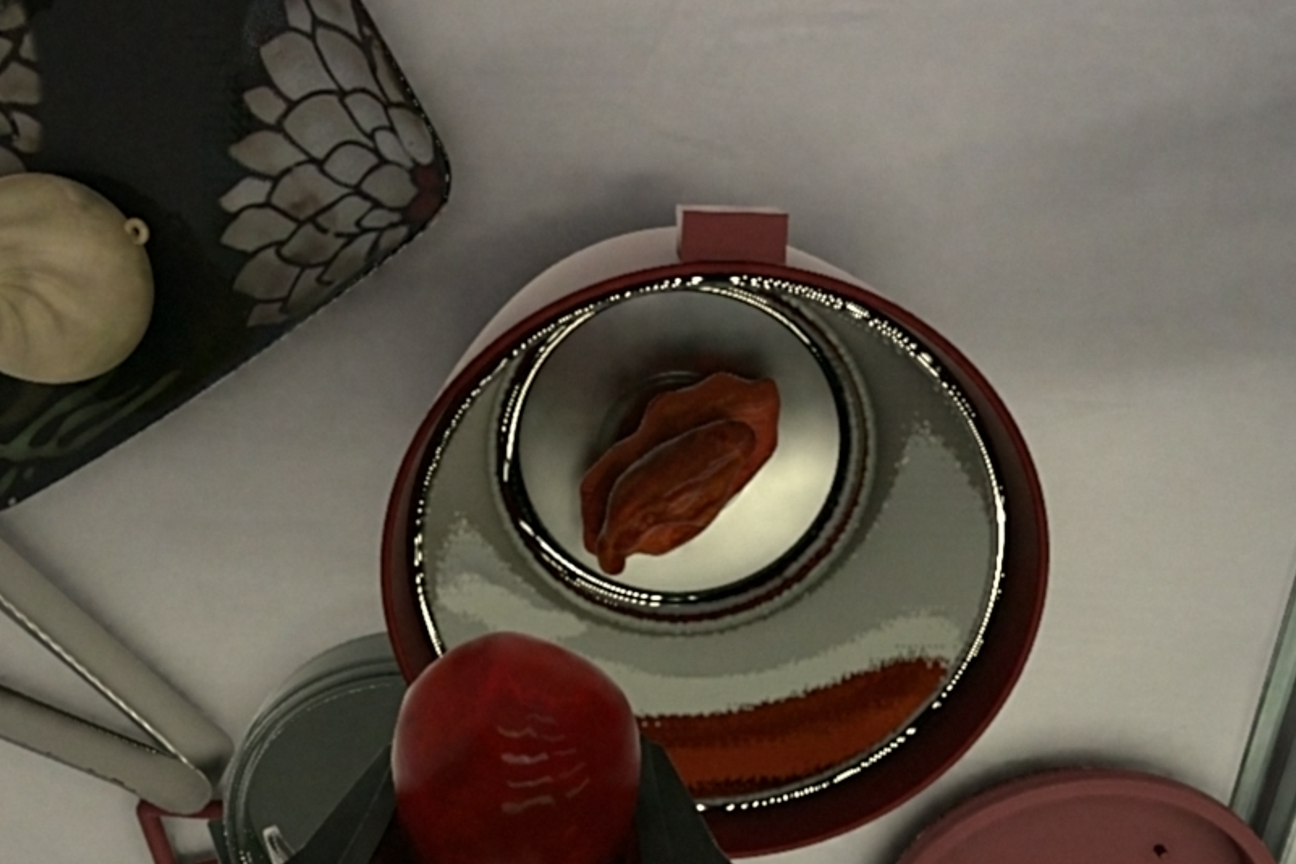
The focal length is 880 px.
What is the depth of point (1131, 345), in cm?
27.0
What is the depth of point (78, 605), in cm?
30.8
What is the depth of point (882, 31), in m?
0.246
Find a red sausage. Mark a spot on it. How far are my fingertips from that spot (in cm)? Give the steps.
Where the fingertips would meet: pixel (528, 838), depth ≈ 12.1 cm
Red sausage: pixel (529, 792), depth ≈ 8.5 cm
Ahead = object depth - fingertip depth = 8.5 - 12.1 = -3.6 cm
Right of the fingertips ≈ 0.2 cm
Down from the fingertips ≈ -2.3 cm
Straight-line distance = √(ahead² + right² + down²) = √((-3.6)² + 0.2² + (-2.3)²) = 4.3 cm
